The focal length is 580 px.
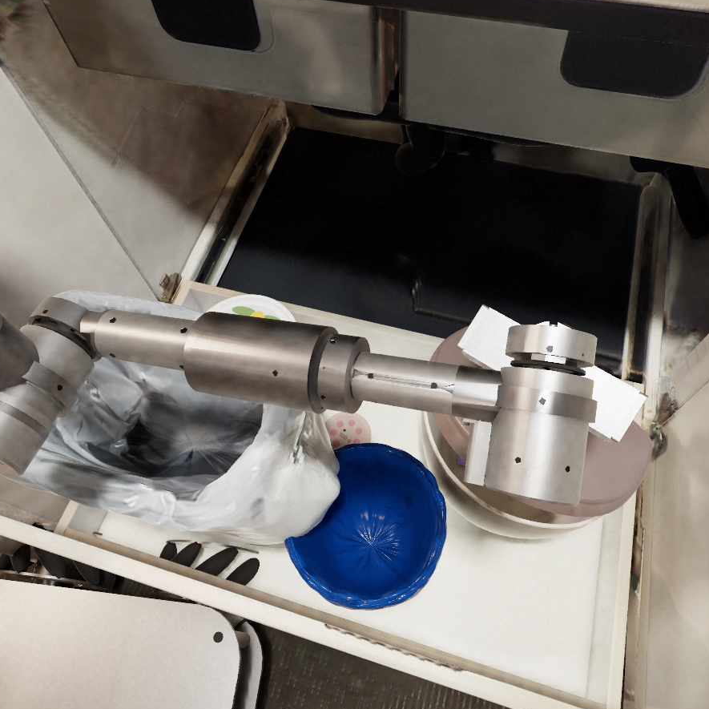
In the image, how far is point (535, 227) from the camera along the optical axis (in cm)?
120.4

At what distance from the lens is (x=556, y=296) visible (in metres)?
1.124

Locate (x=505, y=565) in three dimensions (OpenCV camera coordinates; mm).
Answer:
(232, 322, 899)

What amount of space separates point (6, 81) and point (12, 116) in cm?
3.8

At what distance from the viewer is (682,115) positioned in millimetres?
507

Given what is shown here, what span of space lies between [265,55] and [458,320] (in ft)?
2.136

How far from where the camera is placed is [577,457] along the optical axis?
32.2 cm

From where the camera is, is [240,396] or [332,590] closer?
[240,396]

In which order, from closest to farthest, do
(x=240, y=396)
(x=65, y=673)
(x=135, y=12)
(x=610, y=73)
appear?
1. (x=240, y=396)
2. (x=610, y=73)
3. (x=135, y=12)
4. (x=65, y=673)

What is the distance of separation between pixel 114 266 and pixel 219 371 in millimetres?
608

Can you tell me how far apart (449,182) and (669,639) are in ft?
3.063

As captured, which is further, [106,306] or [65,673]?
[65,673]

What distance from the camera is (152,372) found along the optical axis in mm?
787

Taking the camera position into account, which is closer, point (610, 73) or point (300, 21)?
point (610, 73)

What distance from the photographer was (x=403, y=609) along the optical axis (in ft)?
2.889

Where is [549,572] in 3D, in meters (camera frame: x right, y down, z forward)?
(0.297, 0.330, 0.890)

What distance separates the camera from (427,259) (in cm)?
118.4

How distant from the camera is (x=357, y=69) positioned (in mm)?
564

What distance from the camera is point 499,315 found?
493 millimetres

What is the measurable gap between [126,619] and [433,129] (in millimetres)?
810

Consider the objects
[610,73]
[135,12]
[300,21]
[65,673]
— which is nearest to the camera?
[610,73]

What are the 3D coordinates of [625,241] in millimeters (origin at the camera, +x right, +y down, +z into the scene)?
(552, -230, 1173)

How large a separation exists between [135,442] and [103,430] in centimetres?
5.0
